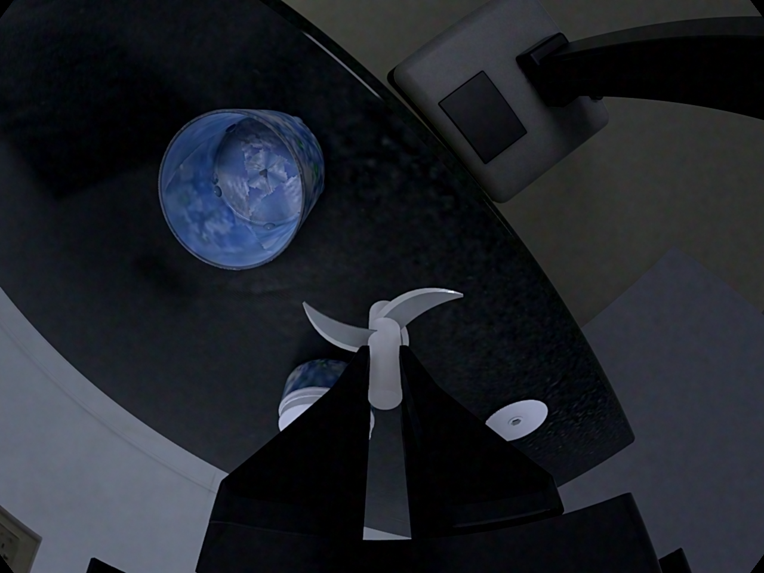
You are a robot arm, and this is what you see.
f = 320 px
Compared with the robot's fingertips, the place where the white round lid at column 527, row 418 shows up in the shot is lower.
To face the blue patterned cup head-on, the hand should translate 10 cm left and 4 cm up.
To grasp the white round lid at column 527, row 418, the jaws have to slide right.
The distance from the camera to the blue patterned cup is 21 cm.
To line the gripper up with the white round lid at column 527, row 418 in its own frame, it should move 18 cm right and 23 cm down.
